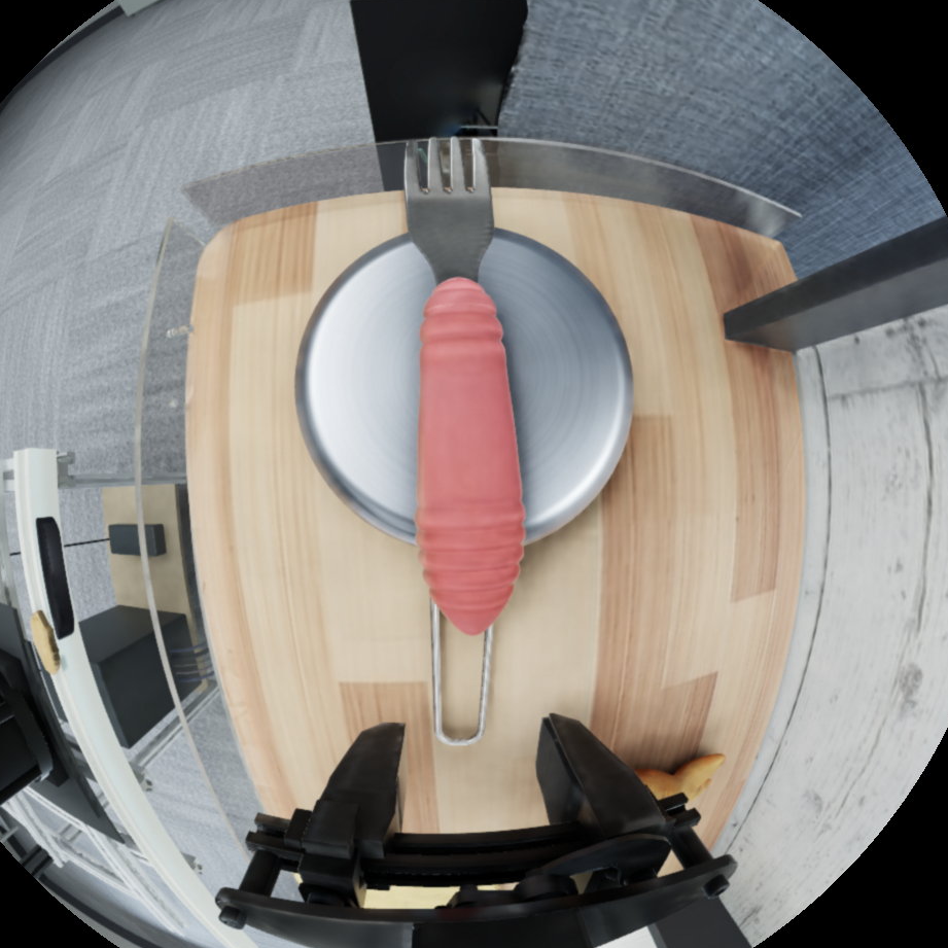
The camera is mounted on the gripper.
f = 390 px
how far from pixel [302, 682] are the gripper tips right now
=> 6.3 cm.
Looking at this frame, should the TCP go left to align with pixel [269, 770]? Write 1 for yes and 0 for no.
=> 1
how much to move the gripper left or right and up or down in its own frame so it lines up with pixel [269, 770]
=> Left by 8.0 cm and down by 4.2 cm.
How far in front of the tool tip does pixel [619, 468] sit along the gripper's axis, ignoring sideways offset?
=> 2.3 cm.
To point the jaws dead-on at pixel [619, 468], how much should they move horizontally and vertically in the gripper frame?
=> Right by 5.0 cm and up by 8.3 cm.
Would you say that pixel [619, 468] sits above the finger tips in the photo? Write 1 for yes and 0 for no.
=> 1.
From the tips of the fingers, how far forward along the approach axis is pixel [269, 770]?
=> 2.4 cm.
